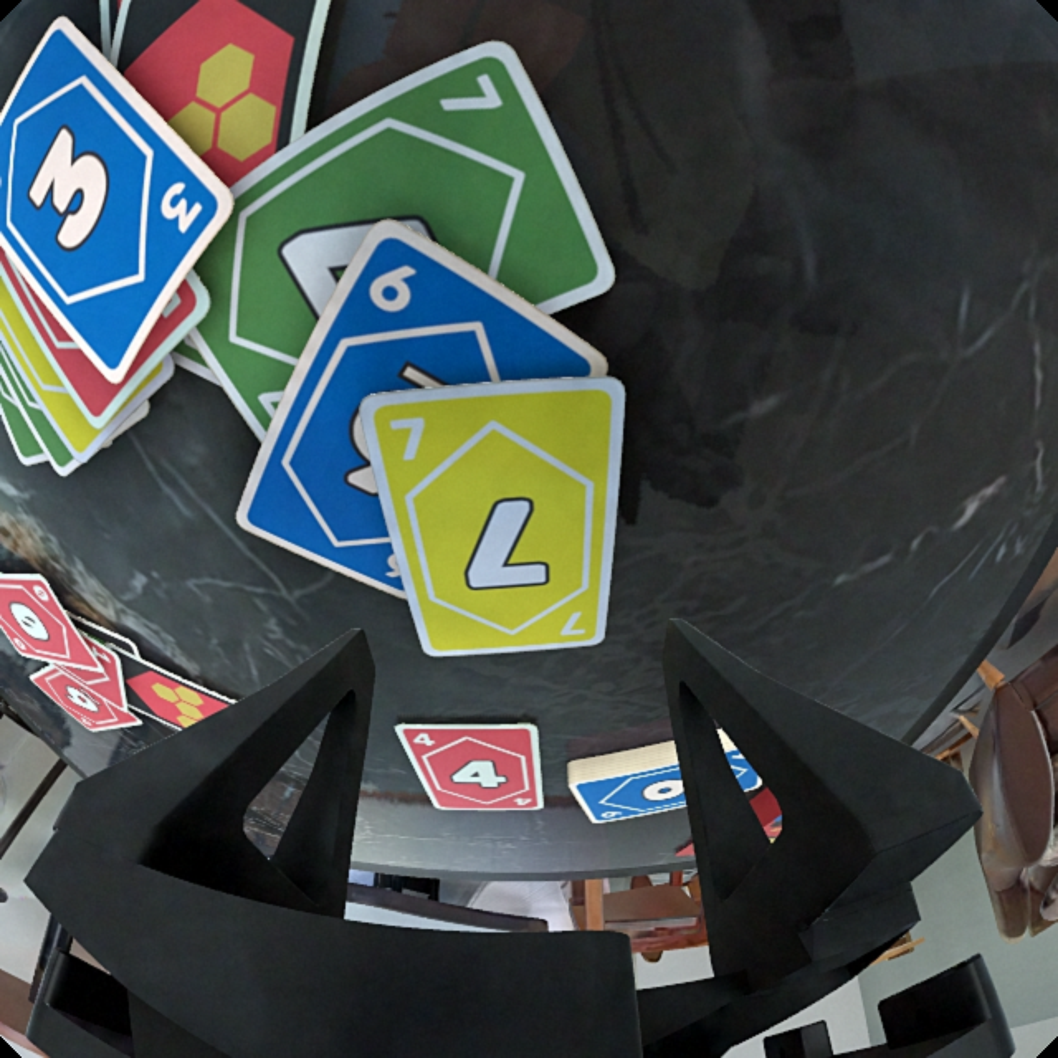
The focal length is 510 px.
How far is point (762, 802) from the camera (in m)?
0.231
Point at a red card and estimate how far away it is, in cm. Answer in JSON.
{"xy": [460, 754], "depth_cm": 19.4}
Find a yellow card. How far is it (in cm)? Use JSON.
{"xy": [486, 465], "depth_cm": 11.1}
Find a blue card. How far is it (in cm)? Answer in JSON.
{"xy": [397, 316], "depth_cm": 8.9}
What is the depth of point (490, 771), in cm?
20.3
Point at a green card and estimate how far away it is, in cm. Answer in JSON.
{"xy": [58, 457], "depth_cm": 10.6}
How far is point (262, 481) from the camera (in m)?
0.111
